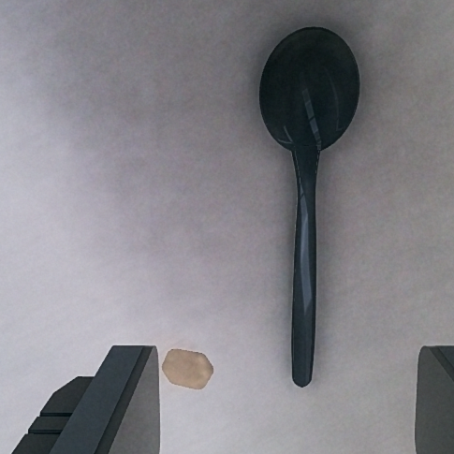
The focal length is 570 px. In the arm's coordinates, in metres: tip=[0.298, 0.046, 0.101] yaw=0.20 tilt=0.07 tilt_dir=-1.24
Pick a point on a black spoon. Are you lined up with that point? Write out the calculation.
Black spoon: pixel (314, 91)
Where the gripper would land: (266, 230)
Error right in the image ≈ 0.014 m
Error up in the image ≈ 0.045 m
Image right, in the arm's axes = (cos(yaw), sin(yaw)) = (cos(0.20), sin(0.20)) = (0.980, 0.199)
Image up, in the arm's axes = (-sin(yaw), cos(yaw)) = (-0.199, 0.980)
Move = error right × image right + error up × image up = 0.014 × (0.980, 0.199) + 0.045 × (-0.199, 0.980) = (0.005, 0.047) m
Goal = tip + move = (0.298, 0.046) + (0.005, 0.047) = (0.303, 0.093) m
Distance to move = √(0.005² + 0.047²) = 0.047 m
Lined up (within 0.02 m)? 0.047 ≥ 0.02, so no
